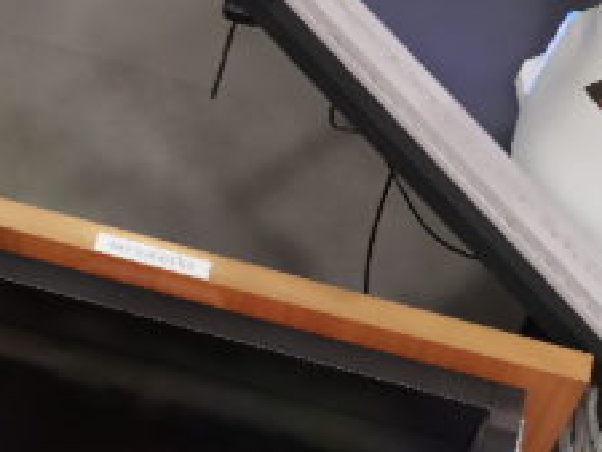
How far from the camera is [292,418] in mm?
1277

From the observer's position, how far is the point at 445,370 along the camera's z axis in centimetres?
125.3

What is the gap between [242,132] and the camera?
237.6 cm

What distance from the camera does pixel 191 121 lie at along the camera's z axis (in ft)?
7.785

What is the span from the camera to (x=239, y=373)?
1.269 m

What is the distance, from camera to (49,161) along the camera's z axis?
2314 mm

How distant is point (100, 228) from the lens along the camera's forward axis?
123.9 centimetres

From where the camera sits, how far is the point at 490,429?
123.6 centimetres
